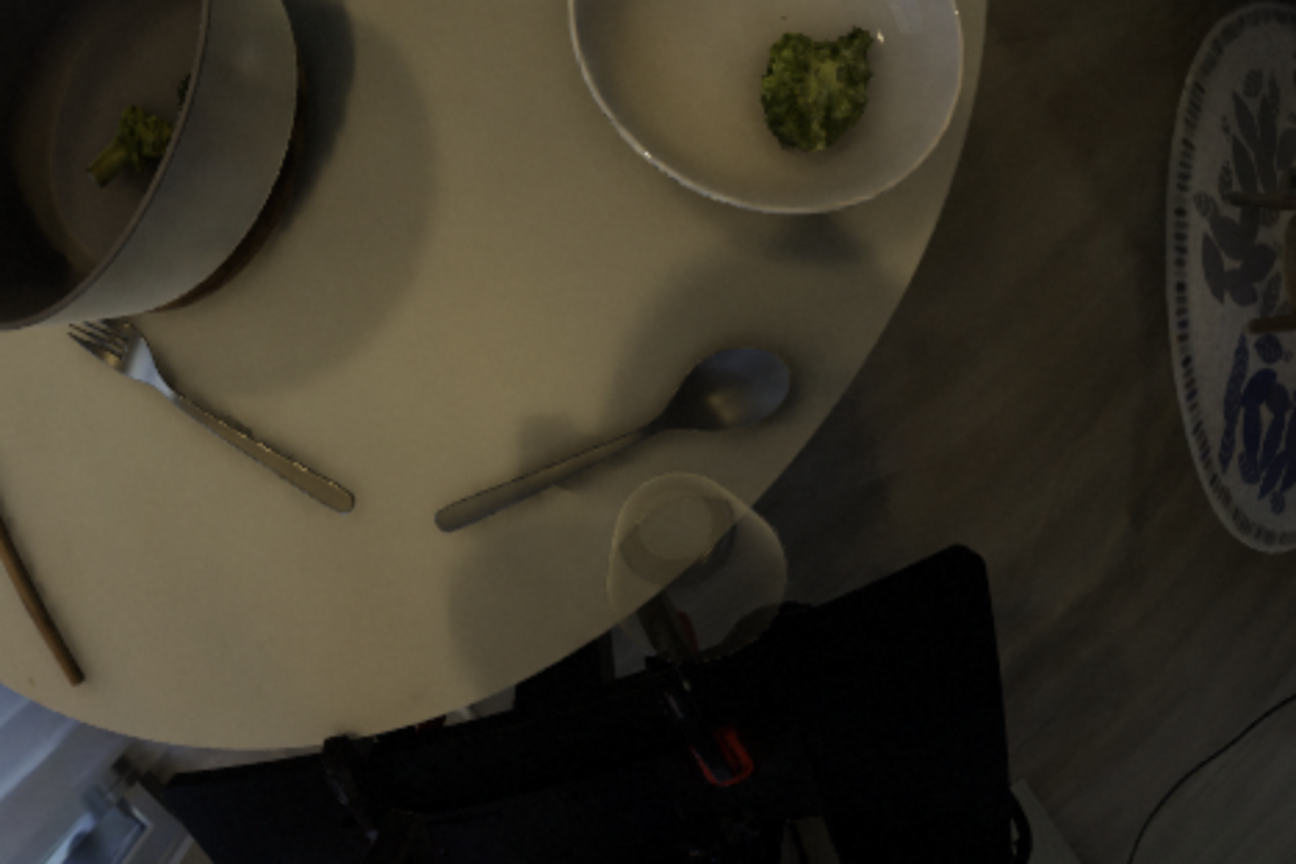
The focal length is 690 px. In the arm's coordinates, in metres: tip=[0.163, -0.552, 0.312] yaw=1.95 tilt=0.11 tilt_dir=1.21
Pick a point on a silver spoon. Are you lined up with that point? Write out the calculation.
Silver spoon: pixel (710, 391)
Spot straight below the gripper: (590, 510)
Offset right in the image: about 0.059 m
Offset up in the image: about 0.059 m
Image right, in the arm's axes = (cos(yaw), sin(yaw)) = (cos(1.95), sin(1.95)) = (-0.370, 0.929)
Image up, in the arm's axes = (-sin(yaw), cos(yaw)) = (-0.929, -0.370)
Move = offset right * image right + offset up * image up = 0.059 * (-0.370, 0.929) + 0.059 * (-0.929, -0.370) = (-0.077, 0.033) m
Target = tip + move = (0.163, -0.552) + (-0.077, 0.033) = (0.086, -0.519) m
Length of the move = sqrt((-0.077)^2 + 0.033^2) = 0.084 m
Lined up (within 0.02 m)? 0.084 >= 0.02, so no
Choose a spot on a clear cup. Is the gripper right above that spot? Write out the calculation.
Clear cup: pixel (702, 588)
Spot straight below the gripper: (590, 510)
Offset right in the image: about 0.055 m
Offset up in the image: about -0.038 m
Image right, in the arm's axes = (cos(yaw), sin(yaw)) = (cos(1.95), sin(1.95)) = (-0.370, 0.929)
Image up, in the arm's axes = (-sin(yaw), cos(yaw)) = (-0.929, -0.370)
Move = offset right * image right + offset up * image up = 0.055 * (-0.370, 0.929) + (-0.038) * (-0.929, -0.370) = (0.015, 0.065) m
Target = tip + move = (0.163, -0.552) + (0.015, 0.065) = (0.178, -0.487) m
Length of the move = sqrt(0.015^2 + 0.065^2) = 0.067 m
Lined up (within 0.02 m)? 0.067 >= 0.02, so no
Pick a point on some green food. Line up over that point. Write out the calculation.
Green food: pixel (798, 70)
Spot straight below the gripper: (590, 510)
Offset right in the image: about 0.092 m
Offset up in the image: about 0.208 m
Image right, in the arm's axes = (cos(yaw), sin(yaw)) = (cos(1.95), sin(1.95)) = (-0.370, 0.929)
Image up, in the arm's axes = (-sin(yaw), cos(yaw)) = (-0.929, -0.370)
Move = offset right * image right + offset up * image up = 0.092 * (-0.370, 0.929) + 0.208 * (-0.929, -0.370) = (-0.227, 0.009) m
Target = tip + move = (0.163, -0.552) + (-0.227, 0.009) = (-0.064, -0.543) m
Length of the move = sqrt((-0.227)^2 + 0.009^2) = 0.227 m
Lined up already (within 0.02 m)? 0.227 >= 0.02, so no
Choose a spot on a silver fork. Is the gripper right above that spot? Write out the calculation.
Silver fork: pixel (145, 364)
Spot straight below the gripper: (590, 510)
Offset right in the image: about -0.242 m
Offset up in the image: about 0.075 m
Image right, in the arm's axes = (cos(yaw), sin(yaw)) = (cos(1.95), sin(1.95)) = (-0.370, 0.929)
Image up, in the arm's axes = (-sin(yaw), cos(yaw)) = (-0.929, -0.370)
Move = offset right * image right + offset up * image up = -0.242 * (-0.370, 0.929) + 0.075 * (-0.929, -0.370) = (0.020, -0.253) m
Target = tip + move = (0.163, -0.552) + (0.020, -0.253) = (0.183, -0.805) m
Length of the move = sqrt(0.020^2 + (-0.253)^2) = 0.254 m
Lined up (within 0.02 m)? 0.254 >= 0.02, so no
